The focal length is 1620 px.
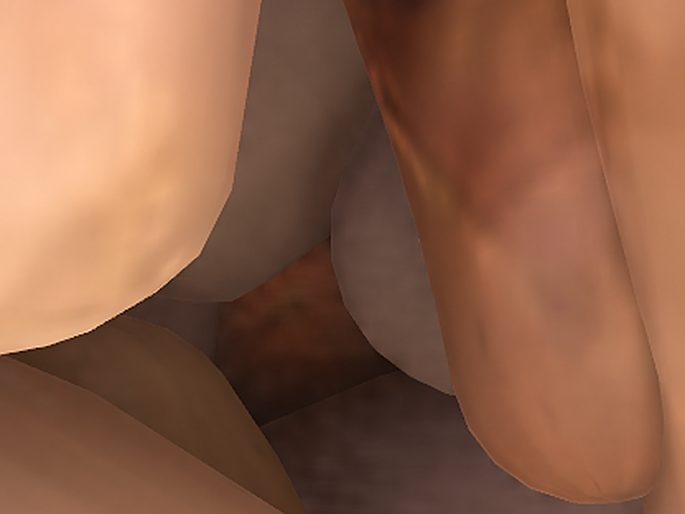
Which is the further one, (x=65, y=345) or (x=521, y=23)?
(x=65, y=345)

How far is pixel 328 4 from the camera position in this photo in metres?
0.43

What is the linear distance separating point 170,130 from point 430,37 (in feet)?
0.33

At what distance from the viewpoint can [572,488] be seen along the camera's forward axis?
1.124ft

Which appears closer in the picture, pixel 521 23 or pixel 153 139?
pixel 153 139

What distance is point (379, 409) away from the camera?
0.47m

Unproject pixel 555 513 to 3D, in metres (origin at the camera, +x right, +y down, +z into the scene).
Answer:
(0.056, 0.067, 0.432)

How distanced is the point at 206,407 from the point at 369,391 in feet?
0.22

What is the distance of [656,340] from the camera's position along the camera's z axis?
0.32 m

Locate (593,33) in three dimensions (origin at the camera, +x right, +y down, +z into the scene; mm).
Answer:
(48, -43, 315)

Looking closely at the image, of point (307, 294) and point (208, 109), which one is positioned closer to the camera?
point (208, 109)

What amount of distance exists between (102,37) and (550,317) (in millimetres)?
123

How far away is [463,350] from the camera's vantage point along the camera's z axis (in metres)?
0.35

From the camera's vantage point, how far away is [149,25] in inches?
9.88

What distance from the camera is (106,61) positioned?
0.815 feet

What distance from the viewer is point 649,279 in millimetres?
319

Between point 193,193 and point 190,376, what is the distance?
0.535ft
